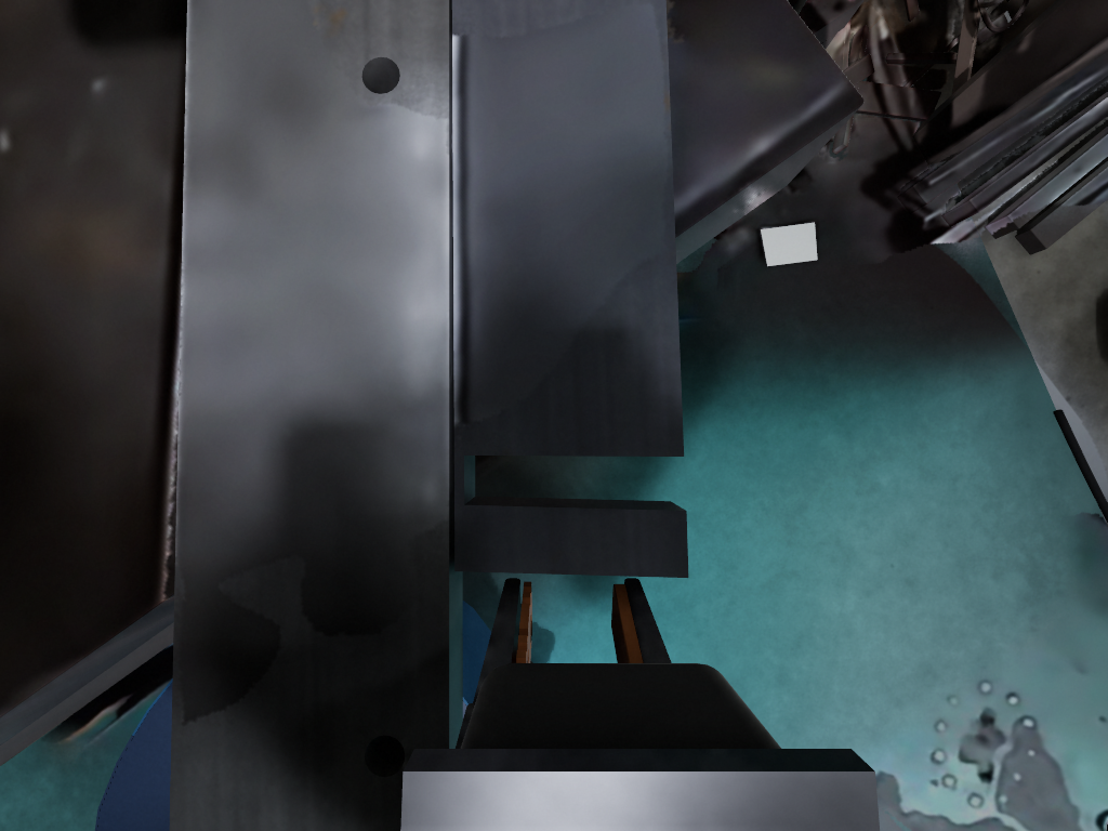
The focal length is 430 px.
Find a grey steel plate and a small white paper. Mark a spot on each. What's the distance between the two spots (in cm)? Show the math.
Grey steel plate: pixel (571, 74), depth ≈ 10.9 cm
Small white paper: pixel (803, 238), depth ≈ 88.1 cm
Difference in the image plane ≈ 57.2 cm
Depth difference = 88.1 - 10.9 = 77.2 cm
Total distance = √(difference in the image plane² + depth difference²) = √(57.2² + 77.2²) = 96.1 cm
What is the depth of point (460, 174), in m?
0.11
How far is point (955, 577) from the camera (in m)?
0.86
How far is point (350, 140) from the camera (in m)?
0.11
